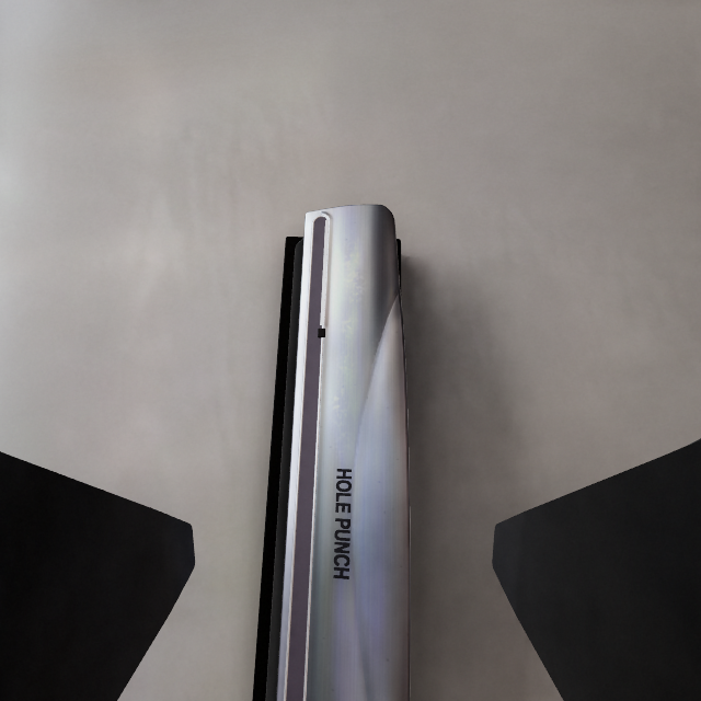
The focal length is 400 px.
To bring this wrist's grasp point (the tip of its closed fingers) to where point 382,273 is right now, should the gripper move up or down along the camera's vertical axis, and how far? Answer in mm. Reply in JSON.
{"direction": "up", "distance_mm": 78}

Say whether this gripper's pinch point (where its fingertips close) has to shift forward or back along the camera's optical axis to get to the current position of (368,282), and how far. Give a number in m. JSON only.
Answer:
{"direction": "forward", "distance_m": 0.060}

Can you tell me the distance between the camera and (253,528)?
0.176m

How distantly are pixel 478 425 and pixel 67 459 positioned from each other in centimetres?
19.2

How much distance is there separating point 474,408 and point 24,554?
0.172 m

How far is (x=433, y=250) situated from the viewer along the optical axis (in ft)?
0.685

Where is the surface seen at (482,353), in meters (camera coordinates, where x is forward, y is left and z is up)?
(0.195, -0.065, -0.001)

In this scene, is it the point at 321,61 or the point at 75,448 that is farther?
the point at 321,61

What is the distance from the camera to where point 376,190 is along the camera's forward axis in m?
0.218

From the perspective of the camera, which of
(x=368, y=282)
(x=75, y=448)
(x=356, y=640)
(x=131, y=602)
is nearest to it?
(x=131, y=602)

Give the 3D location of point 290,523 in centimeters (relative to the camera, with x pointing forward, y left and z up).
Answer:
(14.1, 2.1, -6.1)

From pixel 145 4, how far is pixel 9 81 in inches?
3.75

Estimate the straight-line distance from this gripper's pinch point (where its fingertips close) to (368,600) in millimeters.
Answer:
47

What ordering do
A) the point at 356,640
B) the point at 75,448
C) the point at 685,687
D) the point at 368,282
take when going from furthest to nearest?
the point at 75,448, the point at 368,282, the point at 356,640, the point at 685,687

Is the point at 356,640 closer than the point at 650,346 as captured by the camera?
Yes

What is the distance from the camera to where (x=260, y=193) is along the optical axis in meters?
0.217

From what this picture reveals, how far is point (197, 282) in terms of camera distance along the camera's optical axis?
20.5cm

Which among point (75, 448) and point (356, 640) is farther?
point (75, 448)

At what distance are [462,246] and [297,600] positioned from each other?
0.579ft

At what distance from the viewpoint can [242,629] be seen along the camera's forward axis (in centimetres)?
16.6

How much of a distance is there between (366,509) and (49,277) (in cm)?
19.9

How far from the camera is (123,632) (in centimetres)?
6.8

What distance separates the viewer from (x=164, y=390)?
0.191 m

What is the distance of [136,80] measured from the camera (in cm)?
23.6

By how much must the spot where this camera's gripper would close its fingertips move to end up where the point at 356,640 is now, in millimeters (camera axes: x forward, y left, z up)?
(30, -4, -46)

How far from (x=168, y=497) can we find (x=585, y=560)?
6.73 inches

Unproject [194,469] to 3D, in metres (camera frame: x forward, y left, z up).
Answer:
(0.182, 0.072, -0.055)
